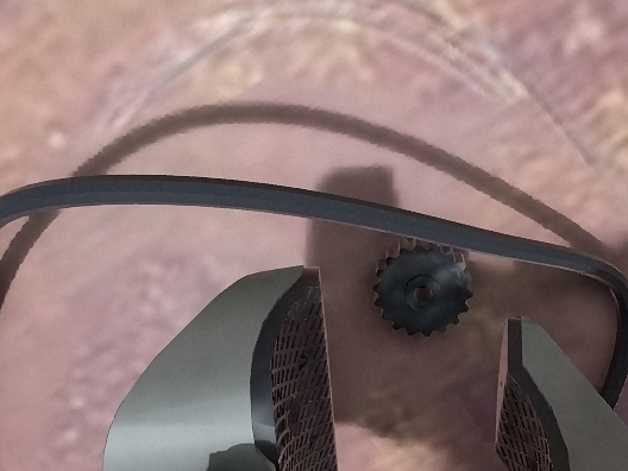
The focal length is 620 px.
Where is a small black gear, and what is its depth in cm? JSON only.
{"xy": [433, 259], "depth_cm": 12.8}
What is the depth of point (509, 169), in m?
0.130
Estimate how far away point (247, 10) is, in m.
0.121
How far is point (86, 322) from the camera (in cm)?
13.8
